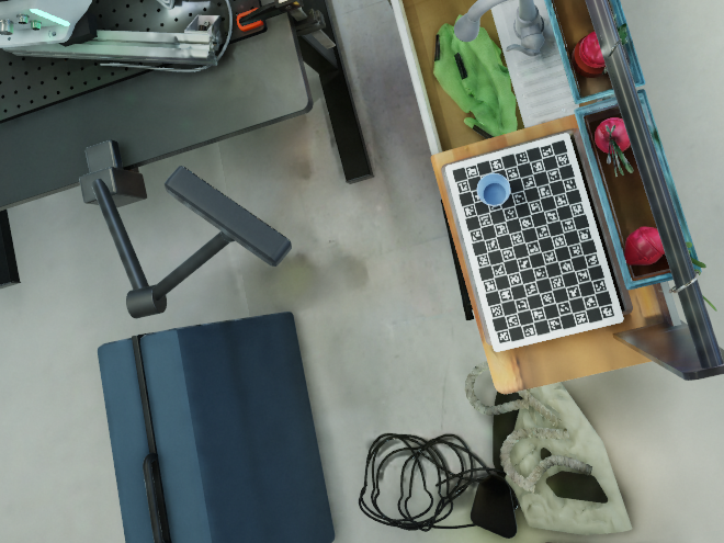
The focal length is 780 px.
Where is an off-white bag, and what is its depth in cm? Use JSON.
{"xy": [562, 461], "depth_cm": 166.3}
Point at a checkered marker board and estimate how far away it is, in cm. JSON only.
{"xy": [534, 244], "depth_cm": 120.8}
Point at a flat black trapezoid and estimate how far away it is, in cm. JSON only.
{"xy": [491, 491], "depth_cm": 173.6}
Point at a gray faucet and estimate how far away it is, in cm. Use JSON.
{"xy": [471, 31], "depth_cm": 115.1}
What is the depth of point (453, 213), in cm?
127.5
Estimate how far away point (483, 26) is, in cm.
140.4
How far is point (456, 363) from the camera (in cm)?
181.5
